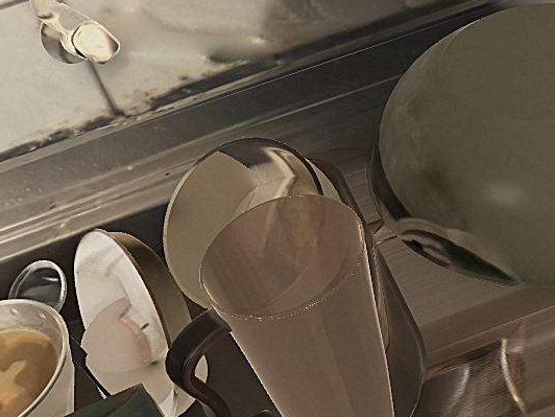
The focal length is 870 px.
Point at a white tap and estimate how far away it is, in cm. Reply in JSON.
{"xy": [74, 43], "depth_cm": 82.6}
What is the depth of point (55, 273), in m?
0.87
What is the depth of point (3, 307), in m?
0.85
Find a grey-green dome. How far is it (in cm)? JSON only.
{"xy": [520, 133], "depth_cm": 76.0}
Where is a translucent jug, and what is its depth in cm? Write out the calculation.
Position in the image: (299, 333)
Edge pixels: (164, 361), (379, 324)
Size in the image = √((379 − 164)² + (361 − 324)²) = 218 px
Actual size ≈ 17.6 cm
Distance = focal length × actual size ÷ size in the image = 870 × 17.6 ÷ 218 = 70.2 cm
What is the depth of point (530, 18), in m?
0.88
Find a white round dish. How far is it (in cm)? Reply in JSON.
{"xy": [159, 292], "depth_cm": 78.1}
